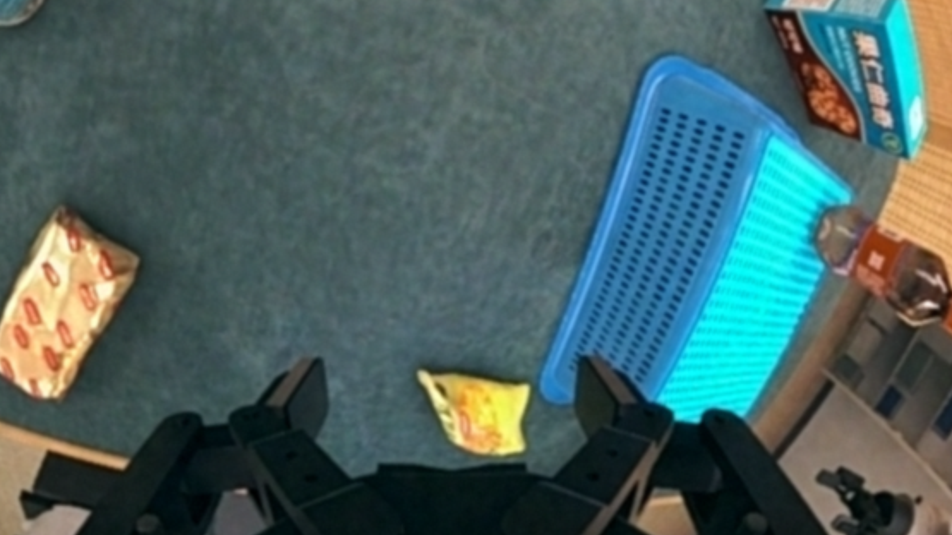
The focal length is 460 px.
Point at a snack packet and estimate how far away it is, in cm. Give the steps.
Pixel: (467, 422)
Edge pixels: (468, 448), (474, 377)
Size in the image = √((474 - 468)² + (448 - 377)²) = 71 px
Real size ≈ 6.2 cm
Depth = focal length × real size / size in the image = 460 × 6.2 / 71 = 40.2 cm
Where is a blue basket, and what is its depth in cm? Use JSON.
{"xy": [729, 366], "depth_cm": 34.9}
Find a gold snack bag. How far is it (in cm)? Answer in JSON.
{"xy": [48, 354], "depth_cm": 25.5}
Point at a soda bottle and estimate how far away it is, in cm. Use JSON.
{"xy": [848, 242], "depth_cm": 25.2}
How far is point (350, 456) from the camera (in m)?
0.425
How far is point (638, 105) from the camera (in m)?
0.305
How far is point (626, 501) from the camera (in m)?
0.084
